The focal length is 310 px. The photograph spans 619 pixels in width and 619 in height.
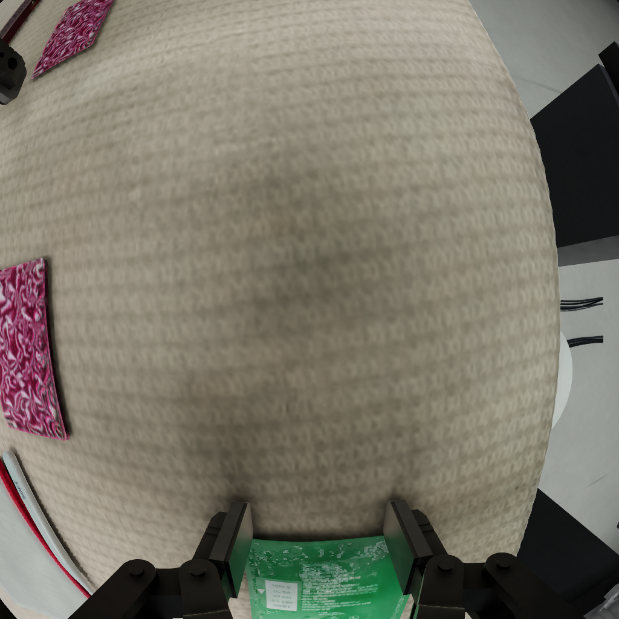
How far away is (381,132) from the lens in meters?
0.105

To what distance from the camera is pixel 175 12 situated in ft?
0.340

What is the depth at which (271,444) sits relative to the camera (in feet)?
0.354

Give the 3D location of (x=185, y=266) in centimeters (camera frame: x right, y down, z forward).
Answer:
(-4.6, -1.6, 10.7)

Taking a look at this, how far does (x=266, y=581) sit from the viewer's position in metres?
0.105

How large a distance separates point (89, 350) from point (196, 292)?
5.8cm

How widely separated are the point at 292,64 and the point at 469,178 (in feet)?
0.299

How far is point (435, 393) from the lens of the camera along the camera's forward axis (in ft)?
0.352

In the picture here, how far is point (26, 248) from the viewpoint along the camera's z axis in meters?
0.106

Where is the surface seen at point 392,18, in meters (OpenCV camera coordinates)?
(0.043, -0.151, 0.103)

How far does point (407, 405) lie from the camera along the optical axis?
0.108m

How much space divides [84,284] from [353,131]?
0.128 metres

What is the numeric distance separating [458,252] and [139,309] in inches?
4.92

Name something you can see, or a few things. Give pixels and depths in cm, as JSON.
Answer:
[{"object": "grey toothbrush", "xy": [11, 465], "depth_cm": 10.1}, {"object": "pink patterned square", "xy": [81, 46], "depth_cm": 10.0}]

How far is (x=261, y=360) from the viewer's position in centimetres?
10.7
